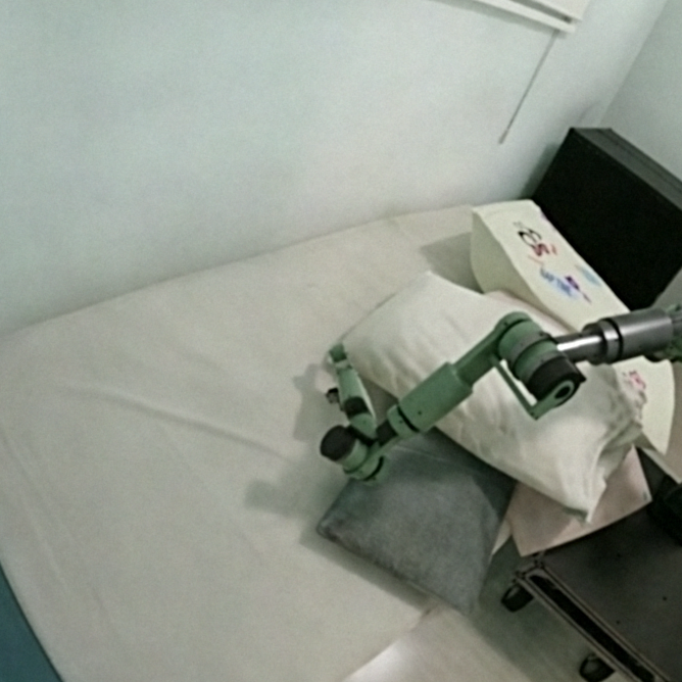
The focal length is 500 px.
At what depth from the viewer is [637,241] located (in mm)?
1797

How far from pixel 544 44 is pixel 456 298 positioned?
1078mm

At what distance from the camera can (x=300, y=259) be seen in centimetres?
133.4

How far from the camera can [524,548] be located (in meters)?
0.916

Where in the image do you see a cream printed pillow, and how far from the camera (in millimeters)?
(561,289), 1278 millimeters

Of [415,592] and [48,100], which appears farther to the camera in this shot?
[415,592]

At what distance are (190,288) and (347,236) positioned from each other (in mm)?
522

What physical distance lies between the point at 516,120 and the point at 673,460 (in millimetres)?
1616

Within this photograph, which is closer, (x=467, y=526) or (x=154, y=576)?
(x=154, y=576)

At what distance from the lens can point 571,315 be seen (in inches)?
48.76

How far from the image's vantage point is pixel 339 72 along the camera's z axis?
102.3cm

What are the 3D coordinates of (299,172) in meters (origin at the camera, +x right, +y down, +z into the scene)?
(-0.110, -0.421, 1.201)

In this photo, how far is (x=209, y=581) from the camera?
74.7 centimetres

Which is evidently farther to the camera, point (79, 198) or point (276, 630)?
point (79, 198)

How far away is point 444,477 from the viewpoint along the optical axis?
2.956 ft

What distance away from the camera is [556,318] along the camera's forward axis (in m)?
1.242

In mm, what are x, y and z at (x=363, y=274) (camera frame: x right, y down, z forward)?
(63, -184, 1363)

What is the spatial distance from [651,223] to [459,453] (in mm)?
1463
